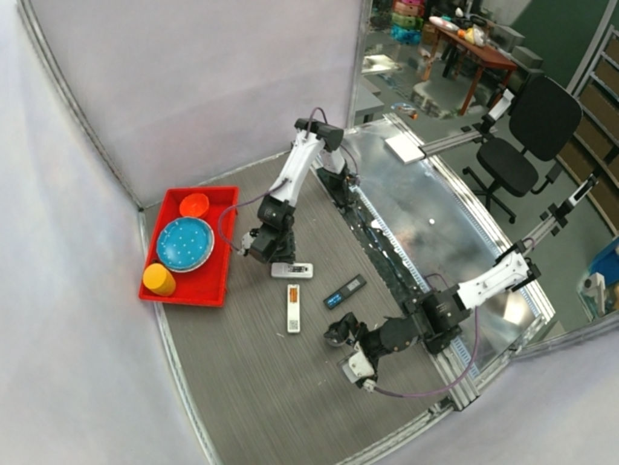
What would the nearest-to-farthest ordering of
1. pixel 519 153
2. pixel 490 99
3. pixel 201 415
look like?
pixel 201 415, pixel 490 99, pixel 519 153

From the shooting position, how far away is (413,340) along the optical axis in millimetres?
413

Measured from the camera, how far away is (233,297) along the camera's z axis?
86.7 centimetres

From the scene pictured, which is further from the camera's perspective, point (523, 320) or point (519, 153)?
point (519, 153)

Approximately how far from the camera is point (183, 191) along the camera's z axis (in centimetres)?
98.5

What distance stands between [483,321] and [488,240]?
1.122 feet

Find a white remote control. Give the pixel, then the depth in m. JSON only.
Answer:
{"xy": [284, 272], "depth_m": 0.893}

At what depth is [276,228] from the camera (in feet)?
2.302

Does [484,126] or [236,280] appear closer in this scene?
[236,280]

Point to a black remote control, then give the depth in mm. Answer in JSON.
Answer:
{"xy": [353, 288], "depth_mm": 875}

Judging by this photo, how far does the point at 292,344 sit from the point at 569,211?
1348 mm

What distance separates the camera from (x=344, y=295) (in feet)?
2.831

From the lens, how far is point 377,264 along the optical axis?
93.3 centimetres

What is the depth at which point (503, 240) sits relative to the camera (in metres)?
0.988

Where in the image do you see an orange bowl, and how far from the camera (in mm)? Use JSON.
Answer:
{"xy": [199, 206], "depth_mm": 1028}

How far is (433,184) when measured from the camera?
3.668 ft

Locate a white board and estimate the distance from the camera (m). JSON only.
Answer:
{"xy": [399, 148], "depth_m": 1.192}

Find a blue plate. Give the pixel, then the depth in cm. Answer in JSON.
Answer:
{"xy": [178, 239], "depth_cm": 91.2}

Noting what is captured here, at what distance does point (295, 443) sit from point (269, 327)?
1.190 feet

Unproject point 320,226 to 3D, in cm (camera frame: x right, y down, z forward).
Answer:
(3.8, -2.0, 100.6)

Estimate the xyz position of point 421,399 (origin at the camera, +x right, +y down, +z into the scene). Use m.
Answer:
(0.336, 0.501, 0.706)

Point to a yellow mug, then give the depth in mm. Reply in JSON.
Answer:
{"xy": [167, 290], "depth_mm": 814}

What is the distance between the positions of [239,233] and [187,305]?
311 millimetres
